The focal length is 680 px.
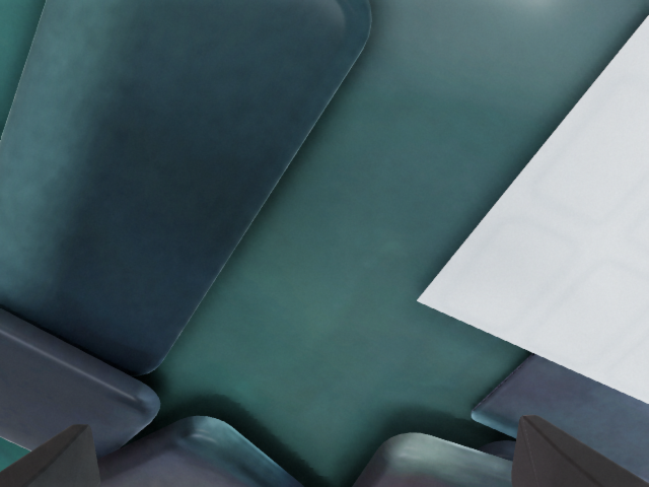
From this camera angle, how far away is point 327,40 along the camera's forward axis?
0.123m

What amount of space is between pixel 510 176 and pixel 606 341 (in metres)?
0.053

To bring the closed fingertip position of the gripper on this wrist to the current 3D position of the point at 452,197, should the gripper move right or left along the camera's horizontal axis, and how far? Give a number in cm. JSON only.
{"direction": "right", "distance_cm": 3.1}

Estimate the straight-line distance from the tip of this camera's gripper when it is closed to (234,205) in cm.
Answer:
5.6

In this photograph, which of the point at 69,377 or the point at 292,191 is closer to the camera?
the point at 292,191

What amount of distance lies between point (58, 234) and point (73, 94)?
36 mm

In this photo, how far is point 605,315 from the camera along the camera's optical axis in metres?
0.161

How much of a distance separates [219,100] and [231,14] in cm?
1.7

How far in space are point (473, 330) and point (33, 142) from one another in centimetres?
11.1

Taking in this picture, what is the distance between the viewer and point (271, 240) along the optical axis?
0.521ft

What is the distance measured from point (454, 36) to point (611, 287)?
0.231 feet

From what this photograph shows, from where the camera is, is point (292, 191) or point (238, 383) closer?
point (292, 191)

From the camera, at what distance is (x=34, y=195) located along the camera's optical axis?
147mm

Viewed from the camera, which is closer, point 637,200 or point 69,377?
point 637,200

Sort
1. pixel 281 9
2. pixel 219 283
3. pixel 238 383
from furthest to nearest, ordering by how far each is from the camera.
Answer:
pixel 238 383, pixel 219 283, pixel 281 9

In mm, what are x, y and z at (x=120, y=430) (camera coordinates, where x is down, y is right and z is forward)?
(51, -56, 185)

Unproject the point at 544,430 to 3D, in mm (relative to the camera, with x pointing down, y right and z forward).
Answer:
(28, 33, 103)

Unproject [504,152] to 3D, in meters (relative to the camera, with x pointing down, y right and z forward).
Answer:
(-0.019, 0.037, 0.142)

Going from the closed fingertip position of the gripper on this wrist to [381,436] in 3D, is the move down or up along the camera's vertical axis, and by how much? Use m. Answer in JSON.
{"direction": "down", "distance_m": 0.022}

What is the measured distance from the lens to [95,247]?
0.506 ft

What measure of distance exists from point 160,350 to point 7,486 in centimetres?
9.0

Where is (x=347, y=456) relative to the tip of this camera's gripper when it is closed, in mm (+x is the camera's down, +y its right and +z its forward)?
(29, 10, 91)

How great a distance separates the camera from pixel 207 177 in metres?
0.142

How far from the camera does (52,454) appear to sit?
95 mm

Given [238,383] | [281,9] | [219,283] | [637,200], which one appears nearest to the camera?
[281,9]

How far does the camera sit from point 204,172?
14.1 centimetres

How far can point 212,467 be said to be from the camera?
7.35 inches
